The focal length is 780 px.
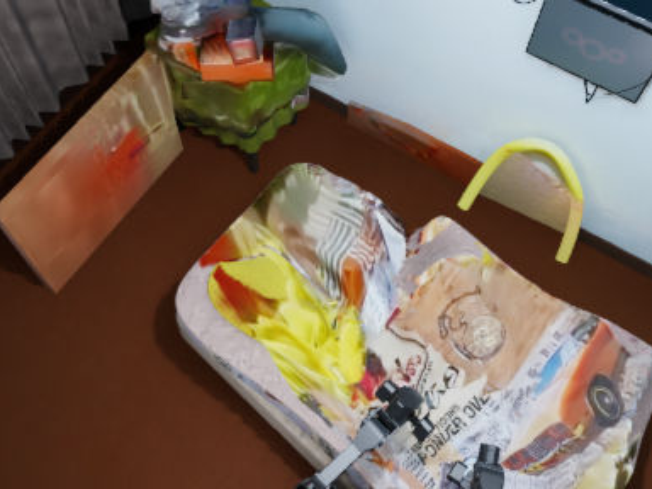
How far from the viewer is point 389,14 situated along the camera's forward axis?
3007 millimetres

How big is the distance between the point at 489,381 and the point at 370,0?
4.938 feet

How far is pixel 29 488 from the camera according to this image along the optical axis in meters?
2.941

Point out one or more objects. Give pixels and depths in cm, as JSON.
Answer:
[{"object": "orange box", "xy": [213, 61], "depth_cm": 294.5}, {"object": "small box", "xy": [238, 31], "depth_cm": 281.1}, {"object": "yellow arch", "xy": [527, 163], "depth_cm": 317.7}, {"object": "collage print fabric", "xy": [255, 297], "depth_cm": 271.5}]

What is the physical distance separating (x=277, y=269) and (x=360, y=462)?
0.768 meters

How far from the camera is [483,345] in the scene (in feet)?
8.551

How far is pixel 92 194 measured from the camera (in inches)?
124.22

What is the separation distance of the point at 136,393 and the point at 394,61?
1704 millimetres

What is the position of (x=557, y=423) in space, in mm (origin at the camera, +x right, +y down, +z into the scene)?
(750, 580, 2525)

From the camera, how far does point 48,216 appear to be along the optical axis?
2.963m

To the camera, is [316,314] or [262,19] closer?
[316,314]

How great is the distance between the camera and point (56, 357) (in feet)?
10.416

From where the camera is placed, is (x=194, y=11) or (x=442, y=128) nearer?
(x=194, y=11)

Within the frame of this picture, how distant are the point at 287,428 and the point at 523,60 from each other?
154.7cm

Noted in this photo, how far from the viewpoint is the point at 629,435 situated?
2.539 meters

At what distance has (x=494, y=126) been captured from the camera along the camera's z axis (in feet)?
10.412

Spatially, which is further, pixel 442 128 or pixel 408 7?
pixel 442 128

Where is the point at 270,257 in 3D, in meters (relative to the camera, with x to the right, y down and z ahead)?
(-0.203, 0.047, 2.864)
